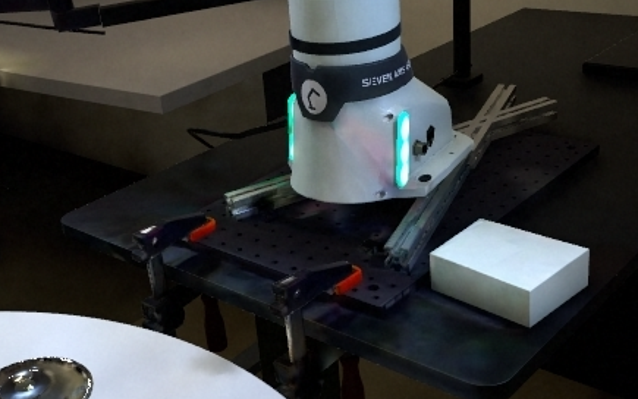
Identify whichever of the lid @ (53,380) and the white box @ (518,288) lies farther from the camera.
the white box

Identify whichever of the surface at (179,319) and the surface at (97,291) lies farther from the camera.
the surface at (97,291)

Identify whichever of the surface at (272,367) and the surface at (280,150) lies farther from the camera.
the surface at (280,150)

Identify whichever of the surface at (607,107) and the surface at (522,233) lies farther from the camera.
the surface at (607,107)

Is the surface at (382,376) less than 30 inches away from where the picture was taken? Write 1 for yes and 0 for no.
0

